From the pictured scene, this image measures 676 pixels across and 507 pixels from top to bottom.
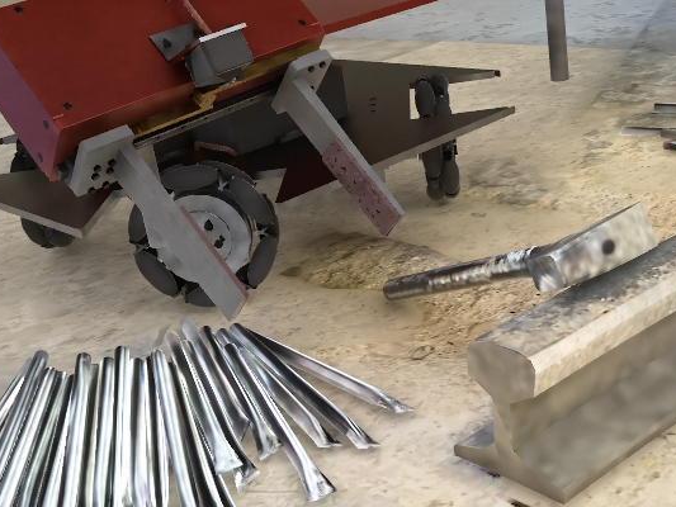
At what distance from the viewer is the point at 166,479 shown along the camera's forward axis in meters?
0.702

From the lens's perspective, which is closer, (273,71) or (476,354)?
(273,71)

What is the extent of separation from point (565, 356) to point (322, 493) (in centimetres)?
18.2

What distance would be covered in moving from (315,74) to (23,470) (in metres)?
0.363

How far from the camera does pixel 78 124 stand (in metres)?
0.475

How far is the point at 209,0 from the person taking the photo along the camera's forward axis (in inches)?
21.32

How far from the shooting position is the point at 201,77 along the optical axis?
0.496 m

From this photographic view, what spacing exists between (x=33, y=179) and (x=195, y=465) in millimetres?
492

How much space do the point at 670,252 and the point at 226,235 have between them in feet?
1.358

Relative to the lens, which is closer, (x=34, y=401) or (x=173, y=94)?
(x=173, y=94)

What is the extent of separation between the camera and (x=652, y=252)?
0.741 metres

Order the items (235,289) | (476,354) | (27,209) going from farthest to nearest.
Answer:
1. (27,209)
2. (476,354)
3. (235,289)

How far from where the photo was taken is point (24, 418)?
2.629 feet

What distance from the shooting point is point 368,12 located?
36.21 inches

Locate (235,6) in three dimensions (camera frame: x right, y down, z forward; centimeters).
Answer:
(-5.4, -12.9, 54.5)

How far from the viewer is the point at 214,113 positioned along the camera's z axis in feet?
1.779

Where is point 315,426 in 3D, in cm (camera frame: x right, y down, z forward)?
(-1.7, 12.5, 75.3)
